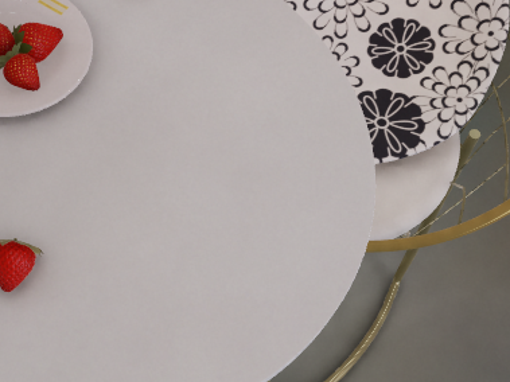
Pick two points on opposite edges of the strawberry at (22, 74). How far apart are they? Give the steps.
Real span ≈ 3.9 cm
Endpoints: (6, 53), (34, 91)
Span in pixels = sqrt((34 - 6)^2 + (91 - 53)^2) = 47 px
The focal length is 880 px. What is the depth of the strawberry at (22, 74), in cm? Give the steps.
Distance = focal length * real span / span in pixels = 880 * 3.9 / 47 = 73.0 cm
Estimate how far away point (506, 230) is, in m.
1.537
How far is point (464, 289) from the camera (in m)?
1.464
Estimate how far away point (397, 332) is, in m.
1.410
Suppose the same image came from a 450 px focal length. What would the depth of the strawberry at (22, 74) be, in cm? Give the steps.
Distance = focal length * real span / span in pixels = 450 * 3.9 / 47 = 37.3 cm
